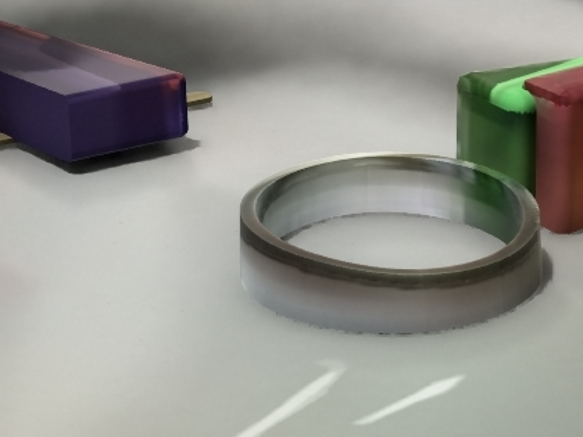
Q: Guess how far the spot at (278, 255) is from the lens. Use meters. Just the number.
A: 0.611
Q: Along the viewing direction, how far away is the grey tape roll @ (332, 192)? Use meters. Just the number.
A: 0.681
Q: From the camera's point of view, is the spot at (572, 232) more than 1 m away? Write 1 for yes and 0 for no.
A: 0
